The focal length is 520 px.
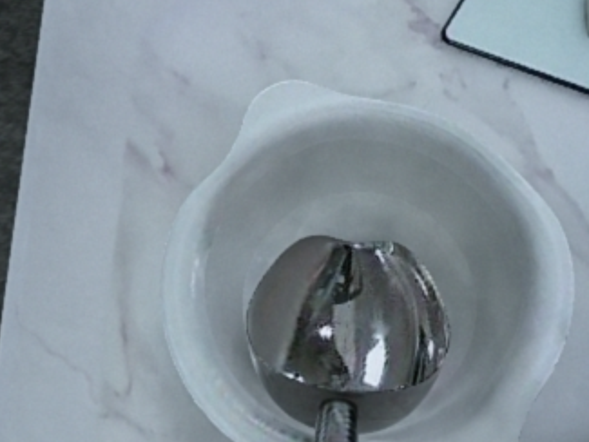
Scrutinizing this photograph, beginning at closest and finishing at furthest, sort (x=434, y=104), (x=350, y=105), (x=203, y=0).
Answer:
(x=350, y=105) → (x=434, y=104) → (x=203, y=0)

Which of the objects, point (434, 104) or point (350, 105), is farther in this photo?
point (434, 104)

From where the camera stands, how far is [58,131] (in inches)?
19.18

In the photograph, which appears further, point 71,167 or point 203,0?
point 203,0

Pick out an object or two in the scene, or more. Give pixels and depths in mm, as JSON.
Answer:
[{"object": "silver metal utensil", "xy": [312, 339], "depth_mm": 313}, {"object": "white whiteboard", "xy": [511, 29], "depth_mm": 471}]

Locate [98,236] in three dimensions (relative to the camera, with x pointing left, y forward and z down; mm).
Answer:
(163, 440, 13)

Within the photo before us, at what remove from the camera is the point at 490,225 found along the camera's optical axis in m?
0.306

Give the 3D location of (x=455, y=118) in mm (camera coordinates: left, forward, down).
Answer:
(-141, 447, -89)

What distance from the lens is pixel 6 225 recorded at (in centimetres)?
127.5

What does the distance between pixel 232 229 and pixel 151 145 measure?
0.183 meters

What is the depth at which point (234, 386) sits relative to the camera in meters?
0.263

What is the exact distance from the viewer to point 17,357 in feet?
1.335

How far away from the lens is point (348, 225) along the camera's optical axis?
394 mm

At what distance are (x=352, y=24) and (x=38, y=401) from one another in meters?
0.420

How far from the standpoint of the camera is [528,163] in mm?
423

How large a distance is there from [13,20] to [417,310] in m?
1.641

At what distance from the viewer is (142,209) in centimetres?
44.6

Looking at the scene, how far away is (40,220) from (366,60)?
0.322m
